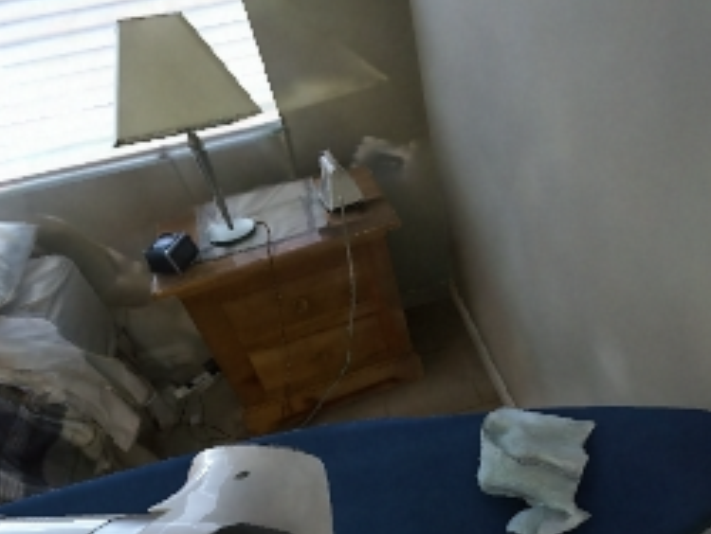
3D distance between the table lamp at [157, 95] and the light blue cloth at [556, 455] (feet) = 3.7
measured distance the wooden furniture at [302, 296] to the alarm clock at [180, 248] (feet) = 1.1
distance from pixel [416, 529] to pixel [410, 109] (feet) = 5.0
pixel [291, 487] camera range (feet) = 0.9
